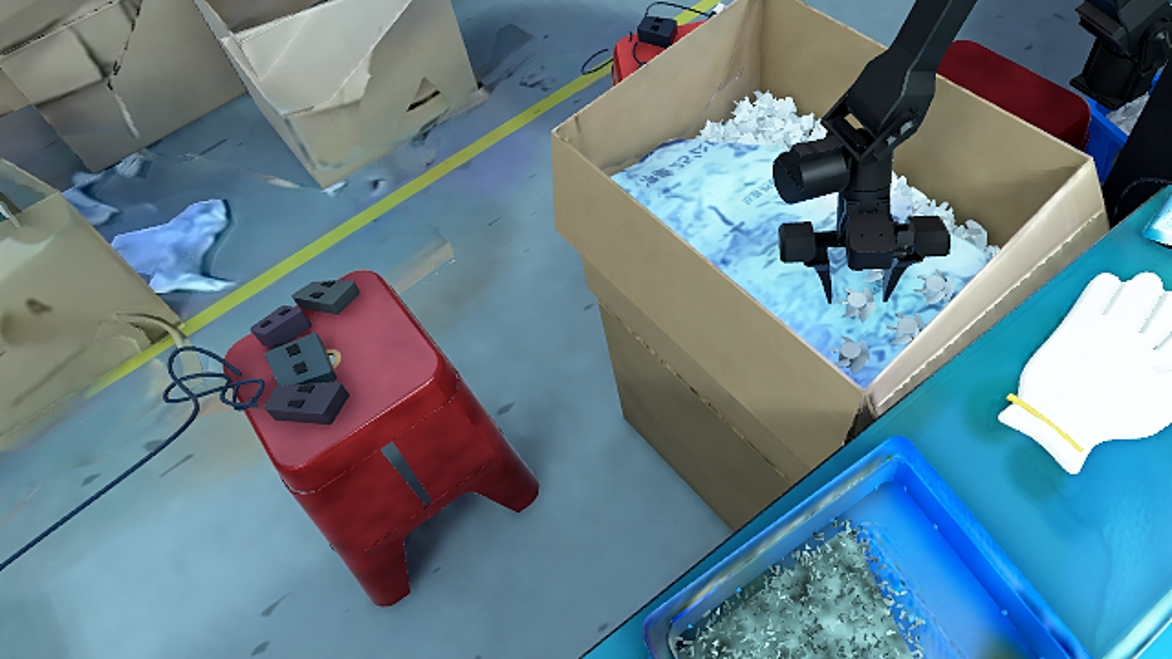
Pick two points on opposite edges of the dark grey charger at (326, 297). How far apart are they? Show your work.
Real size ≈ 9.7 cm
Edges: (293, 297), (354, 297)
Size in the image = 354 - 293 = 61 px
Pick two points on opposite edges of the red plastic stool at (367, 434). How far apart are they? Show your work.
Real size ≈ 30.1 cm
Edges: (290, 492), (455, 370)
Size in the image = sqrt((455 - 290)^2 + (492 - 370)^2) = 205 px
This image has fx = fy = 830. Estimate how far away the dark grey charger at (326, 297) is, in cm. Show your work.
Distance from the camera = focal length * real size / size in the image = 830 * 9.7 / 61 = 132.0 cm
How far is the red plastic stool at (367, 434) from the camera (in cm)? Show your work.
Distance from the camera = focal length * real size / size in the image = 830 * 30.1 / 205 = 121.9 cm
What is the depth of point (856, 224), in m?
0.911
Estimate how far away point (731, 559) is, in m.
0.703
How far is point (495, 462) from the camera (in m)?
1.445
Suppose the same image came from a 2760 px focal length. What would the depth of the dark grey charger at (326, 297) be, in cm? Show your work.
Distance from the camera = focal length * real size / size in the image = 2760 * 9.7 / 61 = 438.9 cm
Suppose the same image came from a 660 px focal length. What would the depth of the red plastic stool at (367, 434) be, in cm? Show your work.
Distance from the camera = focal length * real size / size in the image = 660 * 30.1 / 205 = 96.9 cm
